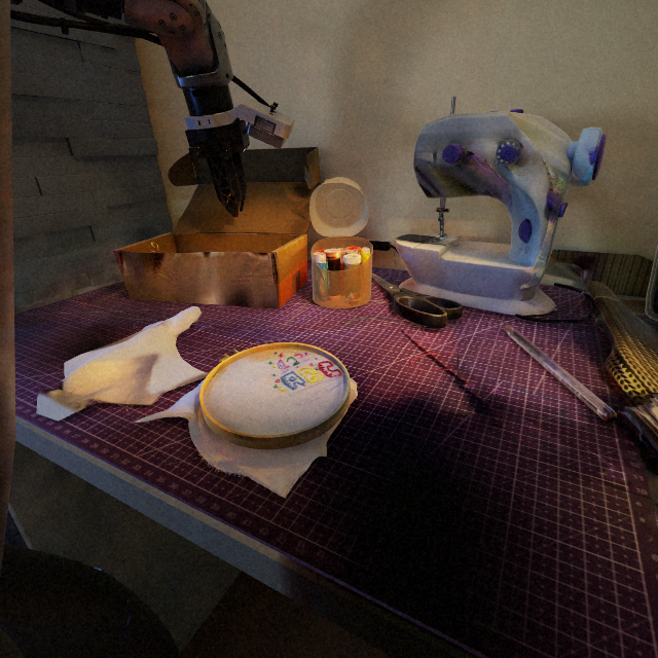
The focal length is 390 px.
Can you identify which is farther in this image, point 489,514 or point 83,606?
point 83,606

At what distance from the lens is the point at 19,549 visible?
0.933 feet

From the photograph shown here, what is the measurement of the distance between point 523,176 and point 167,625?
3.027 feet

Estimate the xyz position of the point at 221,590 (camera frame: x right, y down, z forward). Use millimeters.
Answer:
(-239, 582, 863)

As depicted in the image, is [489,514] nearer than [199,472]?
Yes

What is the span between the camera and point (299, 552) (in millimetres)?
171

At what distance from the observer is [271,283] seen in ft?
1.409

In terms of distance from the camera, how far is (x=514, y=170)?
35.0cm

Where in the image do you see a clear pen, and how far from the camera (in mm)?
(580, 392), 263 mm

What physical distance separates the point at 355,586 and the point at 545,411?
0.173 metres

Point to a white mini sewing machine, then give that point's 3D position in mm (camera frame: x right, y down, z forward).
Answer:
[475, 147], at (137, -169, 361)

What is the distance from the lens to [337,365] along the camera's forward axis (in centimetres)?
28.4

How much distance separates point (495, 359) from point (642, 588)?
18.7 cm

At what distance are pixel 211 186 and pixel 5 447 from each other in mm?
603

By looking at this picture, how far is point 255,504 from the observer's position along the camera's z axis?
0.196 m

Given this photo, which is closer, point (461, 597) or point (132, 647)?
point (461, 597)

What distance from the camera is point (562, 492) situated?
0.196 meters

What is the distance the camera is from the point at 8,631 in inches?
8.94

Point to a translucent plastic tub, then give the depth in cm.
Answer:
(338, 205), 48.6 cm

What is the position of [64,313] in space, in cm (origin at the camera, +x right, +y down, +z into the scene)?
(-31.0, -1.9, 45.3)

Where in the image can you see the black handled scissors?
[422,307]

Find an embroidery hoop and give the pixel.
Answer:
(257, 424)
